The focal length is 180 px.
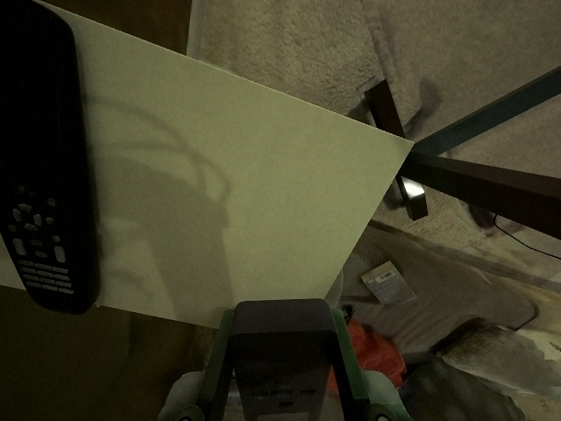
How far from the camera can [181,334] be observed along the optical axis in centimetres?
119.3

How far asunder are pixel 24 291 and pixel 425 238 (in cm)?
151.6

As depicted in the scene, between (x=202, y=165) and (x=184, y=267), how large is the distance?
0.107m

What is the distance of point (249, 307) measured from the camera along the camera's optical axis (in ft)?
0.292

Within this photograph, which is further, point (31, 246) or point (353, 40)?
point (353, 40)

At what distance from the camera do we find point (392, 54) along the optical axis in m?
0.695

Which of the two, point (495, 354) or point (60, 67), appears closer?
point (60, 67)

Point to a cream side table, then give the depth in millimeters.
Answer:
(224, 215), 159 millimeters

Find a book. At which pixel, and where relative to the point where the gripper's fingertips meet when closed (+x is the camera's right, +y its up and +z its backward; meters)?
(390, 295), offset (0.368, -0.223, -0.503)

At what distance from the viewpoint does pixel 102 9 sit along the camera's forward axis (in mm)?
360

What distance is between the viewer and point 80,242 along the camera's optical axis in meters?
0.147

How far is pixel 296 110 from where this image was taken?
0.412 ft

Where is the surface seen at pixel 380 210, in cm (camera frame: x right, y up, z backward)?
(53.3, -0.2, -96.3)

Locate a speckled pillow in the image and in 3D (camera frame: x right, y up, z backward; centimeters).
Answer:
(492, 369), at (75.6, -56.8, -64.7)

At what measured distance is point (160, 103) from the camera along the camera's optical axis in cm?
12.4

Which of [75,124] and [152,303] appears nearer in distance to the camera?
[75,124]

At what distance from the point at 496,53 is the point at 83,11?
1258 millimetres

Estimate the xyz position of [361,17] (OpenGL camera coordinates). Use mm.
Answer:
(292, 694, -654)

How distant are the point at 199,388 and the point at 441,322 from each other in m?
0.986

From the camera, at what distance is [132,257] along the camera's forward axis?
17.8cm
